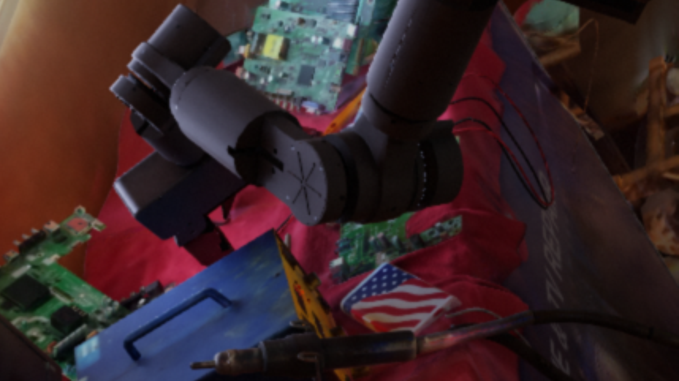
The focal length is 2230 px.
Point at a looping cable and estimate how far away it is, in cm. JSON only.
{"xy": [499, 326], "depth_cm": 217.4}
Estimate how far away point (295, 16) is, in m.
2.840
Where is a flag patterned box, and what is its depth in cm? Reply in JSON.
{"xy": [385, 299], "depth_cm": 232.0}
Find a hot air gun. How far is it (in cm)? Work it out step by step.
Location: (225, 362)
Endpoints: (190, 365), (416, 346)
Size in the image = √((416 − 190)² + (365 − 346)²) = 227 px
Physical size ≈ 21.9 cm
Depth = focal length × physical size ÷ size in the image = 2230 × 21.9 ÷ 227 = 215.1 cm
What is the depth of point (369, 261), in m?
2.432
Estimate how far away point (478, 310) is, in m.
2.233
